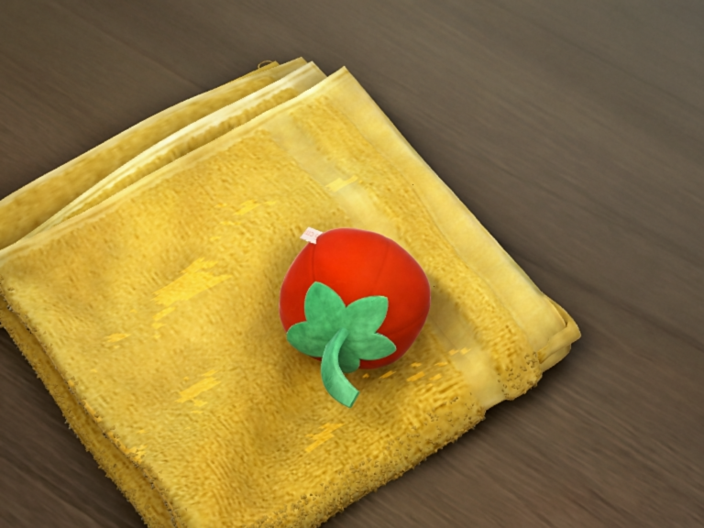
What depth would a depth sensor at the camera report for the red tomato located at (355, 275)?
Roughly 102.0 centimeters.
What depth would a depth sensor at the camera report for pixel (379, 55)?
Roughly 115.4 centimeters.
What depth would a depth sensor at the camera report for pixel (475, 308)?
Roughly 106.4 centimeters.
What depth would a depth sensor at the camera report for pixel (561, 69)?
Roughly 115.3 centimeters.
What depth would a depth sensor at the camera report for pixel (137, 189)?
Roughly 109.5 centimeters.
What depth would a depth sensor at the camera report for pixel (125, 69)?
Roughly 114.6 centimeters.
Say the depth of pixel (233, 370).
Approximately 105.1 centimeters.
